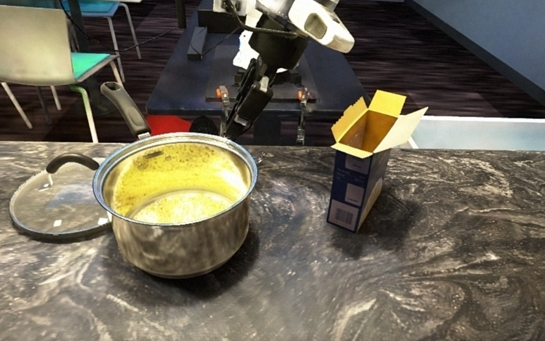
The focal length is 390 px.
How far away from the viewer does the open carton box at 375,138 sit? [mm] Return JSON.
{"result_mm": 556}
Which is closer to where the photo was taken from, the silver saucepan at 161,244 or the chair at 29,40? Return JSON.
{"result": "silver saucepan"}
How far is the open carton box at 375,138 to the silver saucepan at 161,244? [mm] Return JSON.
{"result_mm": 324}
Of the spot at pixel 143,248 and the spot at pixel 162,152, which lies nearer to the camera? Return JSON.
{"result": "spot at pixel 143,248"}
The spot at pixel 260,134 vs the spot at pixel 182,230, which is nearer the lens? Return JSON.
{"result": "spot at pixel 182,230"}
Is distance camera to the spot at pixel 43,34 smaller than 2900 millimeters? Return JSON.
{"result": true}
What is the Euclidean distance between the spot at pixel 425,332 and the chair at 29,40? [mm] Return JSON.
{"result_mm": 1919}
